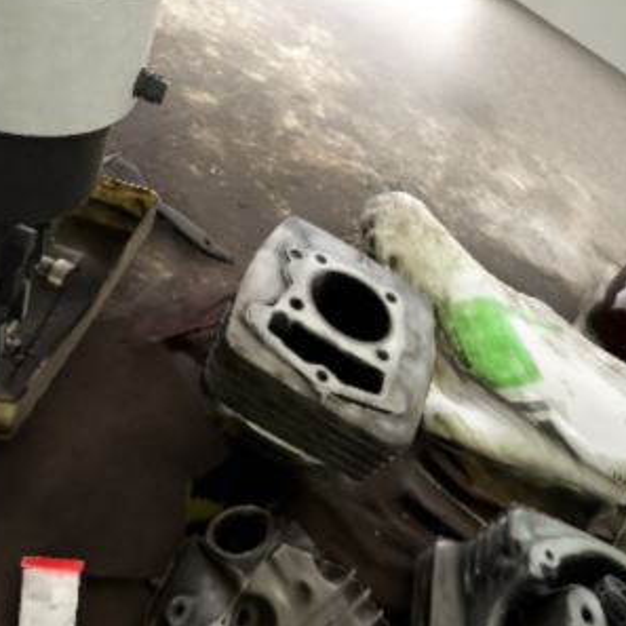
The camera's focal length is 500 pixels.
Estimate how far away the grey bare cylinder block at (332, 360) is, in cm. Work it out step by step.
Real size ≈ 13.0 cm
Endpoints: (228, 304), (423, 409)
Apparent size = √((423 - 228)² + (409 - 304)²) = 221 px
Depth = focal length × real size / apparent size = 500 × 13.0 / 221 = 29.4 cm
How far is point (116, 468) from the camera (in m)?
0.294
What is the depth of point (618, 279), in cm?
61.4
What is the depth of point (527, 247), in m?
0.710
